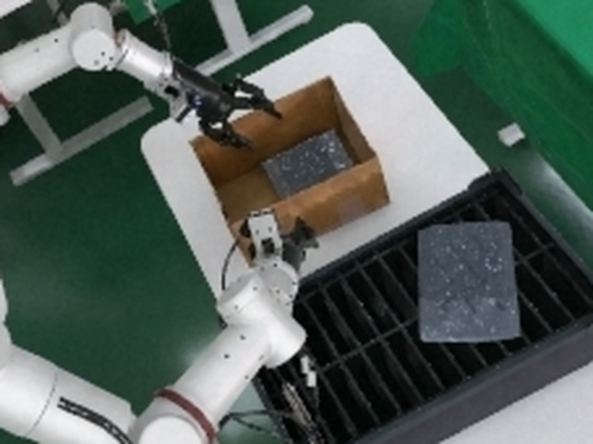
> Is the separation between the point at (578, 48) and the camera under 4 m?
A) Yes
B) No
A)
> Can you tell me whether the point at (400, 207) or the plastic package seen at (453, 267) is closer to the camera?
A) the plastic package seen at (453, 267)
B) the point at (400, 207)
A)
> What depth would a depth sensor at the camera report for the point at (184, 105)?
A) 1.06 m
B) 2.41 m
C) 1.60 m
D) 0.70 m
C)
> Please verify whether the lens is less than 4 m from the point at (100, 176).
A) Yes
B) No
A)
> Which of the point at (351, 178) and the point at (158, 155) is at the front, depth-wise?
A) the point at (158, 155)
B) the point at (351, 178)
B)
